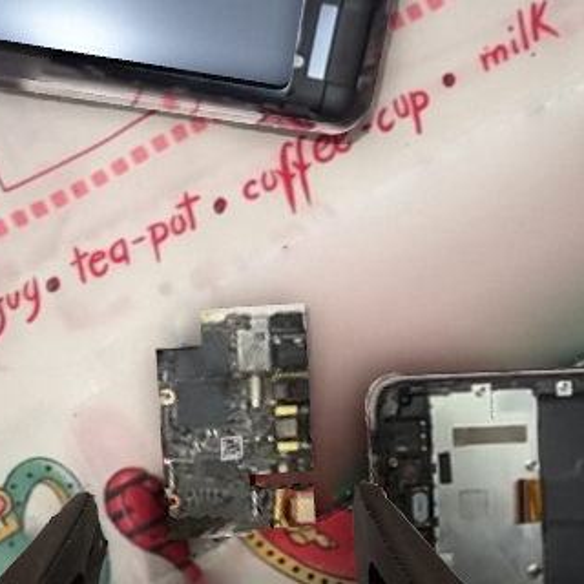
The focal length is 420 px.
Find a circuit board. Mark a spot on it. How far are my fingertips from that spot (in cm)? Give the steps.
Where the fingertips would meet: pixel (226, 506), depth ≈ 9.3 cm
Circuit board: pixel (236, 407), depth ≈ 11.5 cm
Forward = object depth - fingertip depth = 11.5 - 9.3 = 2.2 cm
Right of the fingertips ≈ 0.2 cm
Down from the fingertips ≈ -1.6 cm
Distance = sqrt(forward^2 + right^2 + down^2) = sqrt(2.2^2 + 0.2^2 + (-1.6)^2) = 2.7 cm
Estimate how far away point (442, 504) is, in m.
0.117
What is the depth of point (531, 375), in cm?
11.4
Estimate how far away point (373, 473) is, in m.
0.117
